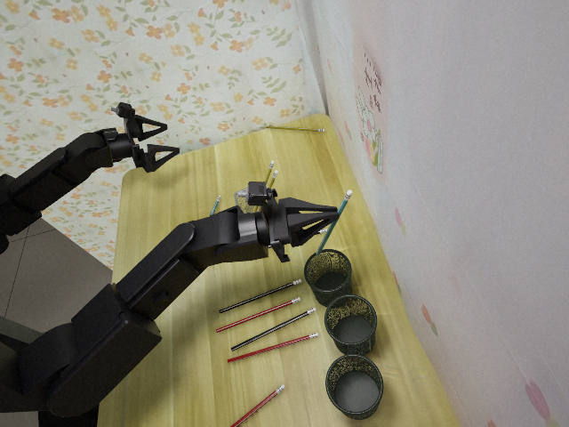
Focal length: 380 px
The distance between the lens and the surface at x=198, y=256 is 59.9 centimetres.
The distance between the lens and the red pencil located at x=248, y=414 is 67.6 centimetres.
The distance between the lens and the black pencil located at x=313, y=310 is 75.5 centimetres.
